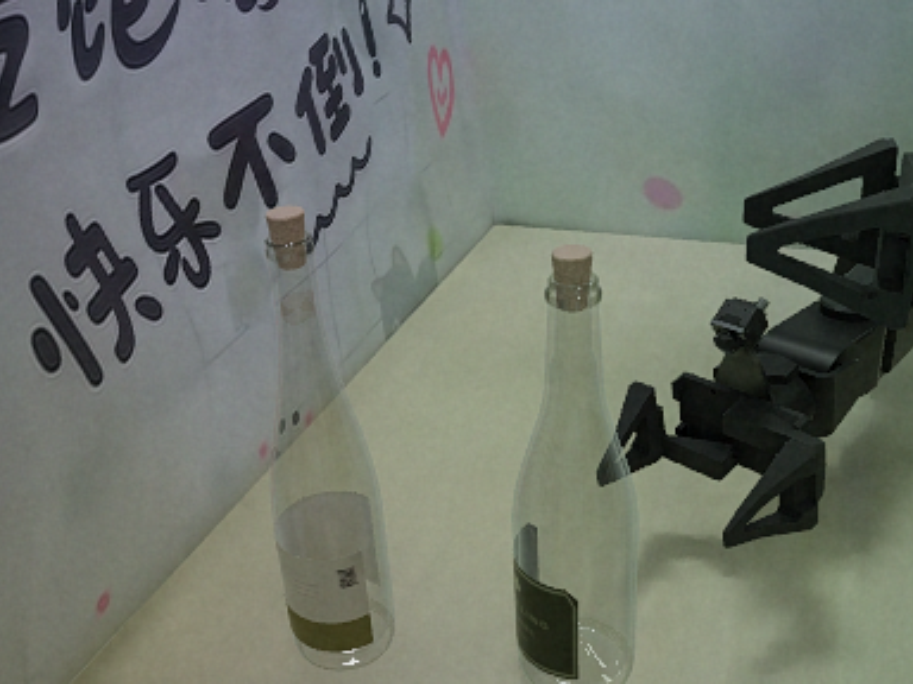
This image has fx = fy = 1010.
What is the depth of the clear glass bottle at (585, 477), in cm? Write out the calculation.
Real size ≈ 6.7 cm
Edges: (518, 477), (632, 477)
Size in pixels = 632 − 518 = 114 px
Depth = focal length × real size / size in pixels = 1010 × 6.7 / 114 = 59.4 cm
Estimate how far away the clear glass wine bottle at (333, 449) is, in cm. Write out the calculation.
Real size ≈ 6.2 cm
Edges: (271, 457), (368, 445)
Size in pixels = √((368 − 271)² + (457 − 445)²) = 98 px
Depth = focal length × real size / size in pixels = 1010 × 6.2 / 98 = 63.9 cm
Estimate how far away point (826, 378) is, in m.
0.712
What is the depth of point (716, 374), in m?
0.721
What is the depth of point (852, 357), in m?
0.745
